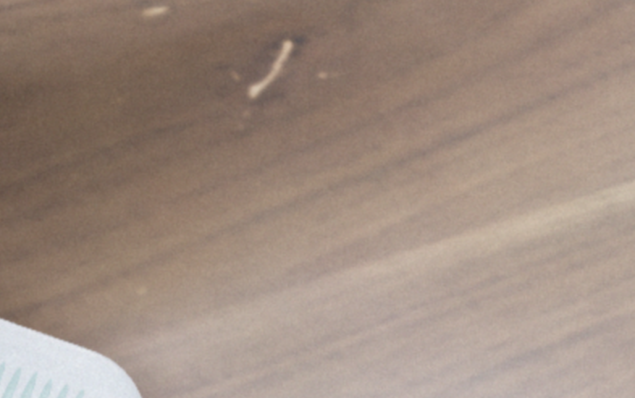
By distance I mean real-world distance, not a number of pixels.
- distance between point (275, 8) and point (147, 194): 66 millimetres
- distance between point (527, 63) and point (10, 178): 133 millimetres
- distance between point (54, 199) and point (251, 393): 60 millimetres
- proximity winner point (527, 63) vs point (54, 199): point (54, 199)
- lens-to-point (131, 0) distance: 338 millimetres
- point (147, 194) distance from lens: 308 millimetres
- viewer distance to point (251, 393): 286 millimetres
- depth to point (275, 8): 347 millimetres
